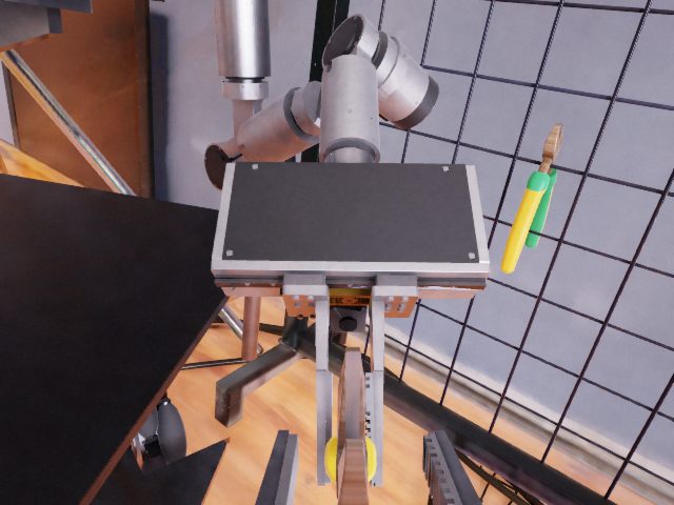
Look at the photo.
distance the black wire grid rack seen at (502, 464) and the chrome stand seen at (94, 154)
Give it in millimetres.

702 millimetres.

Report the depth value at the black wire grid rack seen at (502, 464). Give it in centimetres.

54.2 centimetres.

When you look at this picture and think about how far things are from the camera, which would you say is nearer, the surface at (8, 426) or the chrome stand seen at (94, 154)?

The surface at (8, 426).

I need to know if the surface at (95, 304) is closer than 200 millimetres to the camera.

Nope.

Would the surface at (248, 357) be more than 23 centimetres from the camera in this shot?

Yep.

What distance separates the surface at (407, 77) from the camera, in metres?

0.375 metres.

